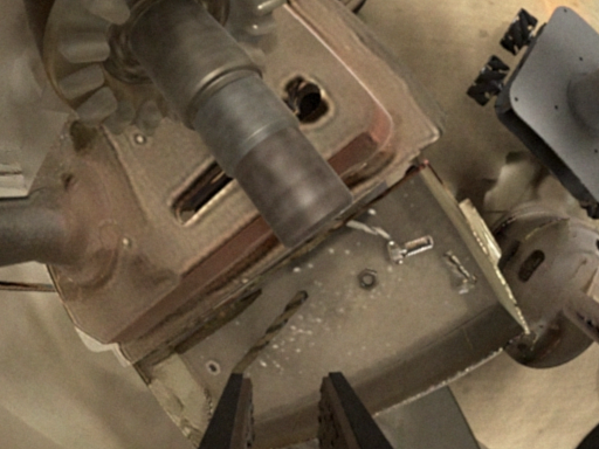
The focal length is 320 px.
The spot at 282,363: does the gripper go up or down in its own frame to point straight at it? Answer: down
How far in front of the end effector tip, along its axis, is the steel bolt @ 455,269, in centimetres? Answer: 12.3 cm
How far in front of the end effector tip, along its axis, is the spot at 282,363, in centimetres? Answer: 19.7 cm
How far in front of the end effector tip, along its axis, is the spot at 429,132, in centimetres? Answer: 7.5 cm
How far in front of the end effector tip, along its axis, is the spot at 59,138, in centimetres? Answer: 13.3 cm
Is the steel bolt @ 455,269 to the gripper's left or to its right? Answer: right
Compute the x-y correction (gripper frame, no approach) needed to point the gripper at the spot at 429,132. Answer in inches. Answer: 3.5 in to the right, then 4.5 in up
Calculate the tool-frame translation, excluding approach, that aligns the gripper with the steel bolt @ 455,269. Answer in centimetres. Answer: 13.3 cm to the right, then 2.8 cm up
